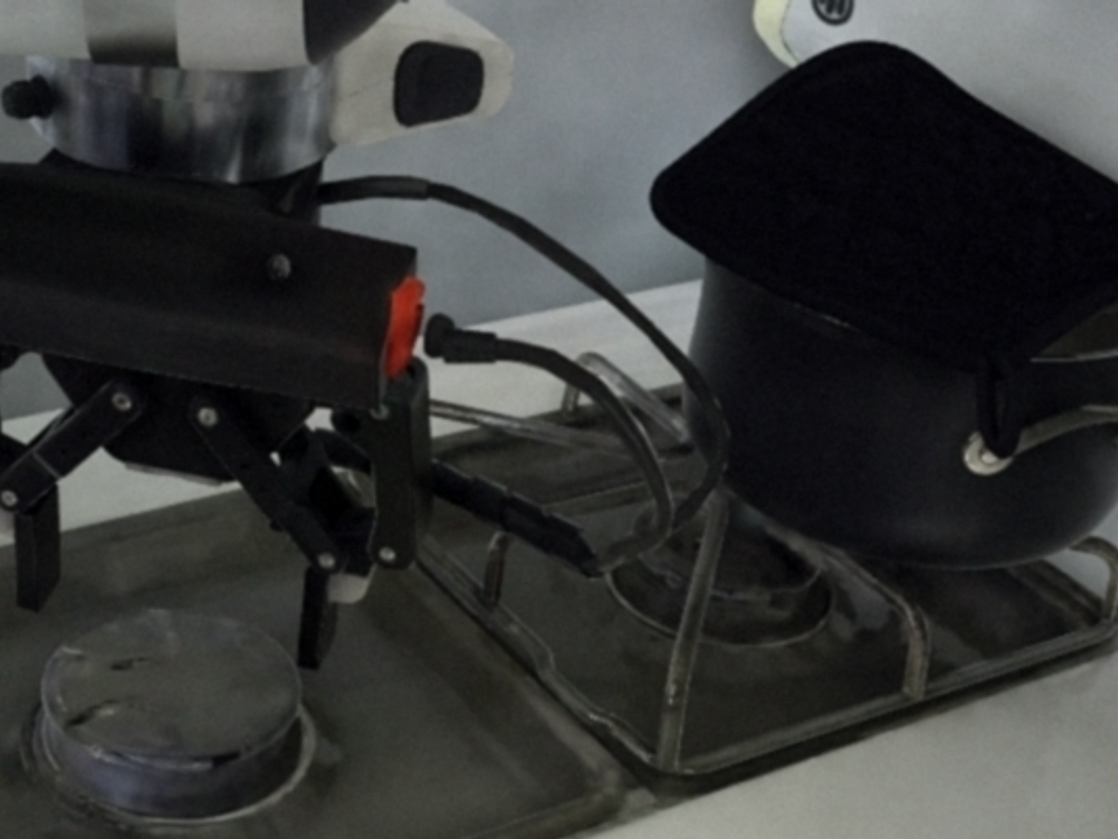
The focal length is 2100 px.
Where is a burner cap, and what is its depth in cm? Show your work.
Pixel: (172, 683)
Edges: (42, 690), (300, 690)
Apparent size = 300 - 42 = 258 px
Real size ≈ 8.3 cm
Distance = focal length × real size / apparent size = 2100 × 8.3 / 258 = 67.6 cm
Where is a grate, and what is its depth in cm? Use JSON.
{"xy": [906, 610], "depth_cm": 70.9}
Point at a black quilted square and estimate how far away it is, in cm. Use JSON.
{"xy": [833, 172], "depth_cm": 74.3}
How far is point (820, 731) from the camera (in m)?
0.699
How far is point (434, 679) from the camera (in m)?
0.742
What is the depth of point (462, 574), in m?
0.754
